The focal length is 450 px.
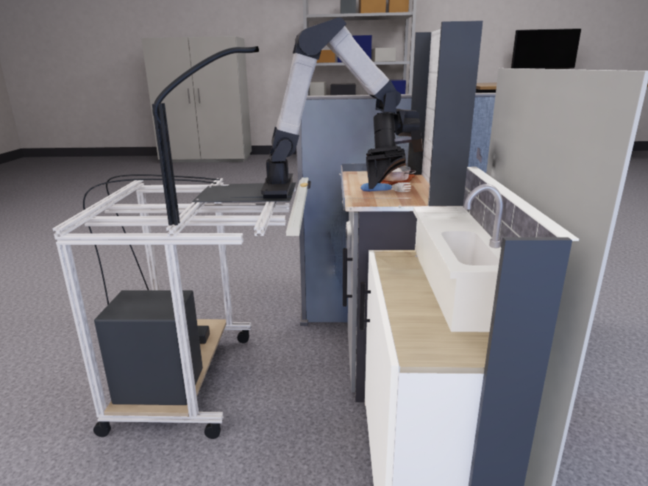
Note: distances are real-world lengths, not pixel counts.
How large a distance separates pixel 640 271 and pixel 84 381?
236.6 centimetres

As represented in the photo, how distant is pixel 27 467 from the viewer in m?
1.116

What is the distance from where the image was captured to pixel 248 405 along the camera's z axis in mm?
1319

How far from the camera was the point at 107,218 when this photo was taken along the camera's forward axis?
1.111 metres

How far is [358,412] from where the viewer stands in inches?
50.94

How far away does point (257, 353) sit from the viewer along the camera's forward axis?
1555 mm

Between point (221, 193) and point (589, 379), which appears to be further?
point (589, 379)

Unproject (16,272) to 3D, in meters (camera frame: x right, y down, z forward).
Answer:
(-1.512, 0.143, 2.179)

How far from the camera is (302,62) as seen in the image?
3.657ft

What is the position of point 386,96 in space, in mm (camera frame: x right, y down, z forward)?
(163, -385, 1174)

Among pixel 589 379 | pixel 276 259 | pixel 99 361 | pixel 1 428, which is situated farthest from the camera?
pixel 276 259

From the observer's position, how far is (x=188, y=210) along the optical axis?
1111mm

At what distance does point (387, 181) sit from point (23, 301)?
65.05 inches

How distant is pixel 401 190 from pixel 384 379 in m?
0.570

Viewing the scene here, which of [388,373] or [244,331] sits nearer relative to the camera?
[388,373]

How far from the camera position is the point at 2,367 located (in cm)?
148.9

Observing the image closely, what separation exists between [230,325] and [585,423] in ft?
3.639

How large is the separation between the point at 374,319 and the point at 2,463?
1007 mm

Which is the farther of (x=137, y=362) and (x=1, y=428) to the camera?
(x=1, y=428)

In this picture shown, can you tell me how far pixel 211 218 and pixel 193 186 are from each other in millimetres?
343

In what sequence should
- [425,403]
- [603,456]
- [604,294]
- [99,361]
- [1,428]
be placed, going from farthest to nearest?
[604,294], [99,361], [1,428], [603,456], [425,403]

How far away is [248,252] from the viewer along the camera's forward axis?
7.830 feet

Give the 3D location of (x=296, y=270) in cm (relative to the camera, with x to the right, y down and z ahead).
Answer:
(-13.3, 13.3, 217.0)
